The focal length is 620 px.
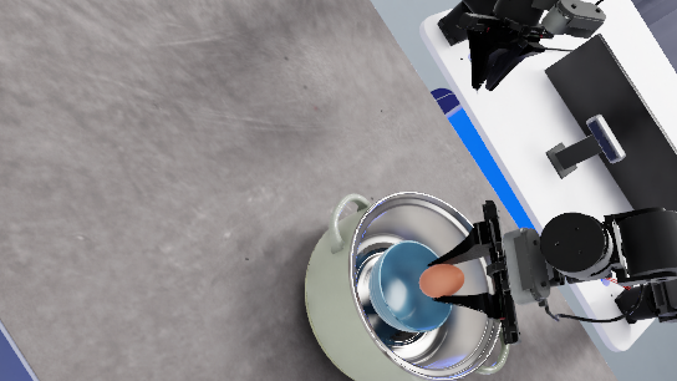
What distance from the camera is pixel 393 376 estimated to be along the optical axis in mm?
731

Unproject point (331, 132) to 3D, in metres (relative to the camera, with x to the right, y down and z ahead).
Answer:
(-0.011, -0.087, 0.950)

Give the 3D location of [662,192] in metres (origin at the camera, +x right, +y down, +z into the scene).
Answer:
(0.614, 0.005, 1.211)

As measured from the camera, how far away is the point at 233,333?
0.751 metres

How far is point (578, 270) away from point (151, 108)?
0.543 meters

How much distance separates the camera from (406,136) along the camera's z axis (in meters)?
1.032

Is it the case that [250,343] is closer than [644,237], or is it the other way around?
[644,237]

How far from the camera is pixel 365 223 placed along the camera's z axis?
0.762 metres

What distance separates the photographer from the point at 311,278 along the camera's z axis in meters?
0.783

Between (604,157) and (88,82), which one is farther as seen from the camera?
(604,157)

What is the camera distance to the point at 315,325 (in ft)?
2.529

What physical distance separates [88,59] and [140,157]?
0.142 m

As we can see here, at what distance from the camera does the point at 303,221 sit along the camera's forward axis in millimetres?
864

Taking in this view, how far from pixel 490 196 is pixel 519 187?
3.29 inches

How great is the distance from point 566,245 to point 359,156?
394 mm

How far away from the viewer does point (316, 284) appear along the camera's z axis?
30.26 inches
